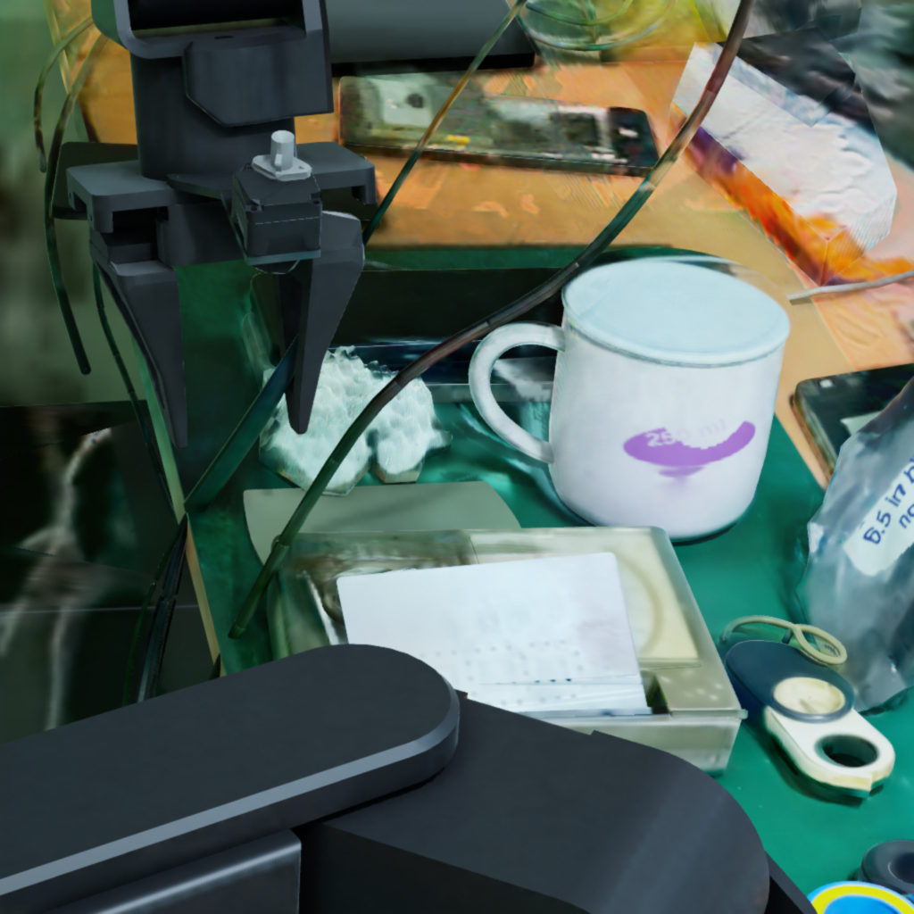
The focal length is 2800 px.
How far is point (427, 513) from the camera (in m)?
1.083
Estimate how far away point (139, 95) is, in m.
0.987
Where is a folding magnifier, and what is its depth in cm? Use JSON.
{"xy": [806, 702], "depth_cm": 97.0}
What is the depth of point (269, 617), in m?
1.007
